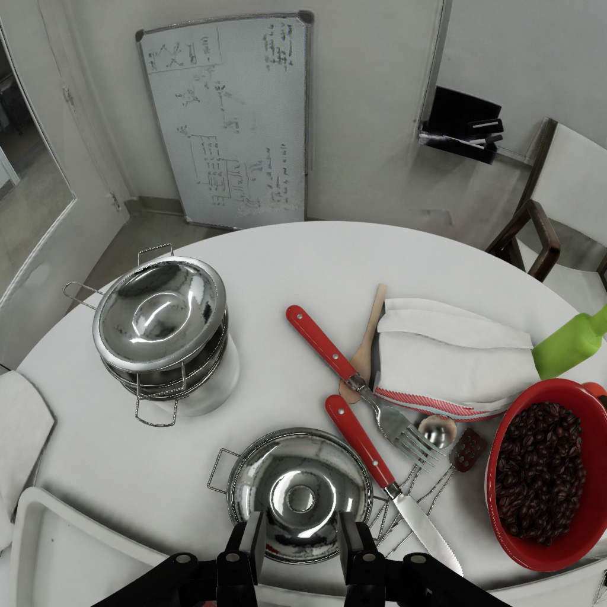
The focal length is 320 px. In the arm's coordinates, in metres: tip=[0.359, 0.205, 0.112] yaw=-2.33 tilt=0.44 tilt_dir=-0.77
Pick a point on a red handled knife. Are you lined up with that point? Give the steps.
Red handled knife: at (375, 460)
Where the gripper would land: (301, 516)
Gap right in the image ~ 0.058 m
Gap up in the image ~ 0.038 m
Image right, in the arm's axes = (cos(yaw), sin(yaw)) = (cos(-2.33), sin(-2.33)) = (-0.688, -0.725)
Image up, in the arm's axes = (-sin(yaw), cos(yaw)) = (0.725, -0.688)
Move = gap right * image right + gap up * image up = 0.058 * (-0.688, -0.725) + 0.038 * (0.725, -0.688) = (-0.012, -0.068) m
Target = tip + move = (0.359, 0.205) + (-0.012, -0.068) = (0.347, 0.137) m
Distance to move = sqrt((-0.012)**2 + (-0.068)**2) = 0.069 m
Lined up (within 0.02 m)? 0.069 >= 0.02, so no
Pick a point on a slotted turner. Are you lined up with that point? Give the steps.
Slotted turner: at (473, 435)
Where the gripper would land: (301, 516)
Gap right in the image ~ 0.150 m
Gap up in the image ~ 0.050 m
Image right, in the arm's axes = (cos(yaw), sin(yaw)) = (cos(-2.33), sin(-2.33)) = (-0.688, -0.725)
Image up, in the arm's axes = (-sin(yaw), cos(yaw)) = (0.725, -0.688)
Move = gap right * image right + gap up * image up = 0.150 * (-0.688, -0.725) + 0.050 * (0.725, -0.688) = (-0.067, -0.143) m
Target = tip + move = (0.359, 0.205) + (-0.067, -0.143) = (0.292, 0.062) m
Distance to move = sqrt((-0.067)**2 + (-0.143)**2) = 0.158 m
Lined up (within 0.02 m)? 0.158 >= 0.02, so no
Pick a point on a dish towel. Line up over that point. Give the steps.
Dish towel: at (481, 361)
Where the gripper would land: (301, 516)
Gap right in the image ~ 0.159 m
Gap up in the image ~ 0.111 m
Image right, in the arm's axes = (cos(yaw), sin(yaw)) = (cos(-2.33), sin(-2.33)) = (-0.688, -0.725)
Image up, in the arm's axes = (-sin(yaw), cos(yaw)) = (0.725, -0.688)
Move = gap right * image right + gap up * image up = 0.159 * (-0.688, -0.725) + 0.111 * (0.725, -0.688) = (-0.029, -0.192) m
Target = tip + move = (0.359, 0.205) + (-0.029, -0.192) = (0.330, 0.013) m
Distance to move = sqrt((-0.029)**2 + (-0.192)**2) = 0.194 m
Lined up to begin with (within 0.02 m)? 0.194 >= 0.02, so no
